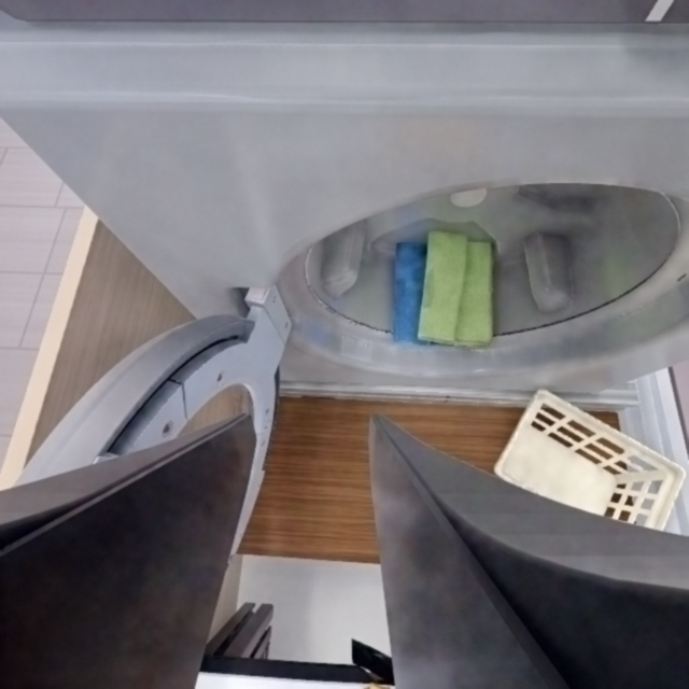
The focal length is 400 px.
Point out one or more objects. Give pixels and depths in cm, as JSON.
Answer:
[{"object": "green cloth", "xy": [461, 315], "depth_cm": 36.4}, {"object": "cream plastic basket", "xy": [582, 484], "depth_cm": 42.9}]

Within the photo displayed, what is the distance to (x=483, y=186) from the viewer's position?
0.142 meters

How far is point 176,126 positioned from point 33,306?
1762 mm

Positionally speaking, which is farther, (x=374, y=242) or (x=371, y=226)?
(x=374, y=242)

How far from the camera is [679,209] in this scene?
0.192 meters

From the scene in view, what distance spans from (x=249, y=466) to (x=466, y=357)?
1.057ft

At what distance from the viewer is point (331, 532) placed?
0.422m

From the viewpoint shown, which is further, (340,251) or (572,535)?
(340,251)

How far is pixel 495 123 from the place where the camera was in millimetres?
116

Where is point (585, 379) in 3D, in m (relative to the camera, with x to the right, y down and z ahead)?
(0.226, 0.033, 0.374)

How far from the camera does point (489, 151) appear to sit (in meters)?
0.126

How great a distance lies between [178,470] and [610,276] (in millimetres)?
335

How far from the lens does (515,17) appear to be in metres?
0.103

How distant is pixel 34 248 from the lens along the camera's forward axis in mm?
1574

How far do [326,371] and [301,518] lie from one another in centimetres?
16.6

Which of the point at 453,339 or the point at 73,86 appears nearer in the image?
the point at 73,86

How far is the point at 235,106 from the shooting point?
0.116m

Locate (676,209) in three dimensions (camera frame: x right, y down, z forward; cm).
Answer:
(16.2, -6.6, 19.4)
